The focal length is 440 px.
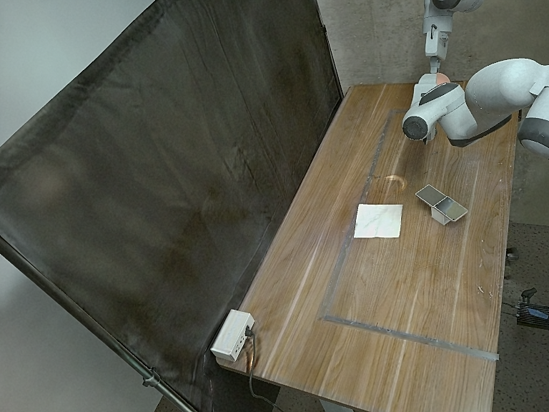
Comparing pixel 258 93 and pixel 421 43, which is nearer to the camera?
pixel 258 93

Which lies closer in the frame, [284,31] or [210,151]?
[210,151]

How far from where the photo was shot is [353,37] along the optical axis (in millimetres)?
2000

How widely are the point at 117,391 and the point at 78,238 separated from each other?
4.684 ft

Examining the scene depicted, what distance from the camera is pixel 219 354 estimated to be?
1.282 meters

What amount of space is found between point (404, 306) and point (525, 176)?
1.312 meters

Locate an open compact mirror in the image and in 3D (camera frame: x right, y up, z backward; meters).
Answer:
[440, 205], at (0.524, 0.001, -1.401)

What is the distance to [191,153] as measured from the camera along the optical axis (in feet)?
3.688

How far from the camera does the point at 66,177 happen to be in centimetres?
76.9

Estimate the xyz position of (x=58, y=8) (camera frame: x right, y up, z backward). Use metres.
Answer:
(-0.758, 0.692, -1.563)

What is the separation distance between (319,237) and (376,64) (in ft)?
3.181

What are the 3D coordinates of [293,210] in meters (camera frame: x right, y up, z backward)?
(0.071, -0.017, -1.664)

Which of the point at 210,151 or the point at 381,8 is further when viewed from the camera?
the point at 381,8

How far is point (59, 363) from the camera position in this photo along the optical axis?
1.692 m

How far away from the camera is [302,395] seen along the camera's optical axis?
6.742 ft

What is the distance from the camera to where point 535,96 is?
2.826 ft

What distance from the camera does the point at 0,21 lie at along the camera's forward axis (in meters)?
1.391

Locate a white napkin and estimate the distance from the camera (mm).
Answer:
[385, 219], 1504 mm

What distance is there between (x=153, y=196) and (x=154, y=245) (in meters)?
0.111
